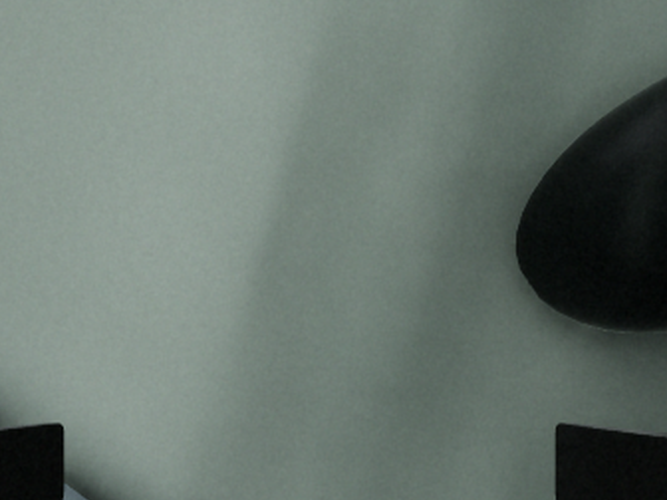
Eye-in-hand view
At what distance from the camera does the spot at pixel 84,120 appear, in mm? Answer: The camera is 149 mm from the spot at pixel 84,120.
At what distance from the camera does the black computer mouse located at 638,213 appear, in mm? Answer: The camera is 120 mm from the black computer mouse located at 638,213.
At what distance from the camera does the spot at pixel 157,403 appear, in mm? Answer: The camera is 159 mm from the spot at pixel 157,403.
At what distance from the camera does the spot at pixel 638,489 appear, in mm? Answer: The camera is 70 mm from the spot at pixel 638,489.
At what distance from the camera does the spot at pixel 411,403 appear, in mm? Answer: The camera is 160 mm from the spot at pixel 411,403.
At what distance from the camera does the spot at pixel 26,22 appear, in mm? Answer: The camera is 145 mm from the spot at pixel 26,22.
